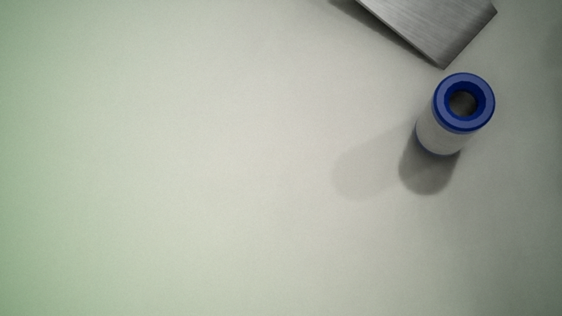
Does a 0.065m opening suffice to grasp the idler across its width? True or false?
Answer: True
